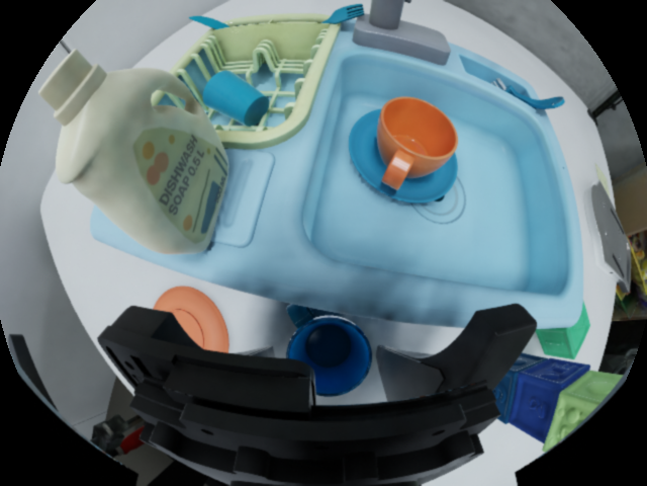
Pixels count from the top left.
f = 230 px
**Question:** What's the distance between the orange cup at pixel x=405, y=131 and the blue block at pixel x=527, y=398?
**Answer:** The distance is about 254 mm.

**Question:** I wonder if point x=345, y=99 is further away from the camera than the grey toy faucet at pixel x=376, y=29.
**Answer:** Yes.

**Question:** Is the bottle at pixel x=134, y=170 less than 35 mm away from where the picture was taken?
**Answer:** No.

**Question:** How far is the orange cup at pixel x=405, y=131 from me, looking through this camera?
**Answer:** Approximately 172 mm.

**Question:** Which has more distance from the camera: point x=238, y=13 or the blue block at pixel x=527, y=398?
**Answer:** Probably point x=238, y=13.

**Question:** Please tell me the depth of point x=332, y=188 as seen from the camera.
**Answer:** That's 171 mm.

